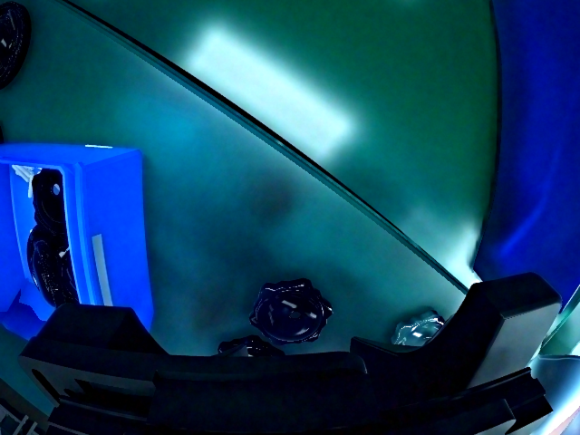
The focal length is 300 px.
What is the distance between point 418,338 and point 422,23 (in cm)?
20.0

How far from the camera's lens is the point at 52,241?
0.482 ft

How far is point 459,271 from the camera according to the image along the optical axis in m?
0.199

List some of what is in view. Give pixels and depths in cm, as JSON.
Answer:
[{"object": "black scalloped disc", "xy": [288, 331], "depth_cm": 16.5}]

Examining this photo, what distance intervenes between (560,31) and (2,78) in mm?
389

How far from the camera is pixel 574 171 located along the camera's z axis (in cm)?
15.0

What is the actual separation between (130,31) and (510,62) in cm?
24.8

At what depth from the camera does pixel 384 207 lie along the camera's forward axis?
0.599 ft

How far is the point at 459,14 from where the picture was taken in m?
0.143

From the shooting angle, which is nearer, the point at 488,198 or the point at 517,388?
the point at 517,388

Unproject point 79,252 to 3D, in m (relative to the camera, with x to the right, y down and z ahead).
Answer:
(-0.078, 0.013, 0.092)

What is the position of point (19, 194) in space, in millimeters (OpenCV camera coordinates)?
(-183, -16, 145)

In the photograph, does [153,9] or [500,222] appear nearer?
[153,9]

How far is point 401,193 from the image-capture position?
0.590 feet

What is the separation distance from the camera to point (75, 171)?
0.278 feet

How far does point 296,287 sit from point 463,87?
0.163 metres

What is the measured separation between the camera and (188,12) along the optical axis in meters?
0.143

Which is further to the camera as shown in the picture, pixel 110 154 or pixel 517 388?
pixel 110 154
